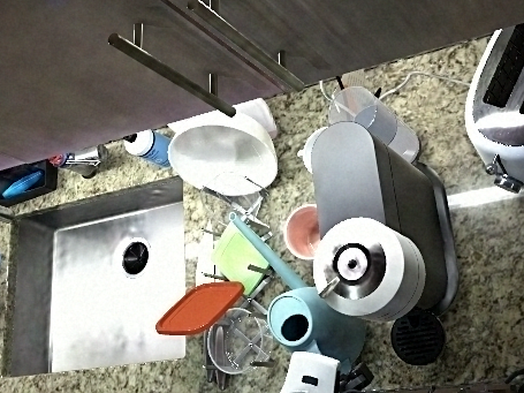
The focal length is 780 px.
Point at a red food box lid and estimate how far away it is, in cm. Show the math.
Location: (185, 312)
Edges: (169, 335), (232, 281)
Apparent size = √((232 - 169)² + (335 - 281)²) = 83 px
Physical size ≈ 16.5 cm
Distance = focal length × physical size / apparent size = 780 × 16.5 / 83 = 155.1 cm
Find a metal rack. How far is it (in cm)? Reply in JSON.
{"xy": [263, 284], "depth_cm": 150.1}
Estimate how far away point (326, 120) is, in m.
1.543
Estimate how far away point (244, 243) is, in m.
1.513
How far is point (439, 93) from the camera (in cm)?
143.5
